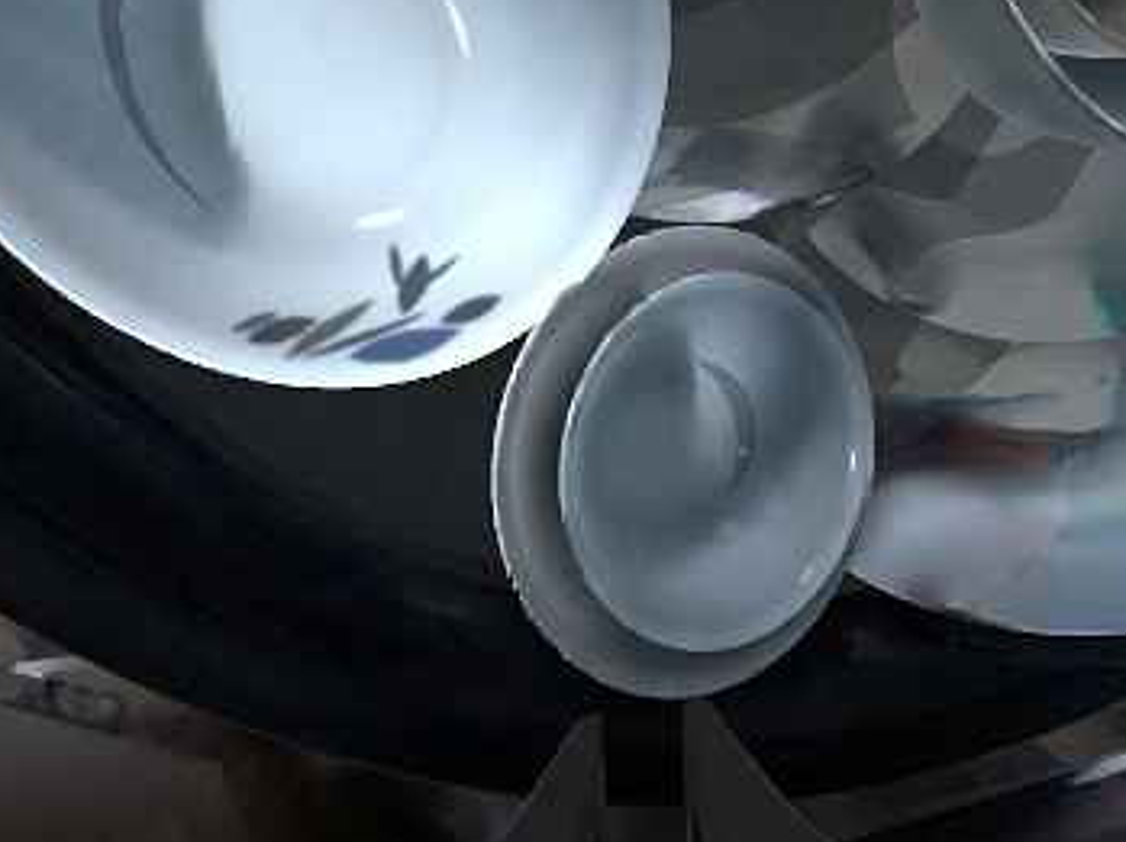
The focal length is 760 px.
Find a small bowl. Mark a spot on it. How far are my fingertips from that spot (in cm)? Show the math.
Where the fingertips would meet: at (643, 743), depth ≈ 11.2 cm
Small bowl: at (730, 553), depth ≈ 25.9 cm
Forward = object depth − fingertip depth = 25.9 − 11.2 = 14.7 cm
Right of the fingertips ≈ 3.1 cm
Down from the fingertips ≈ -1.7 cm
Distance = √(forward² + right² + down²) = √(14.7² + 3.1² + (-1.7)²) = 15.1 cm
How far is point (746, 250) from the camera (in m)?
0.220
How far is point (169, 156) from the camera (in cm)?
19.6
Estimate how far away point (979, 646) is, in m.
0.262
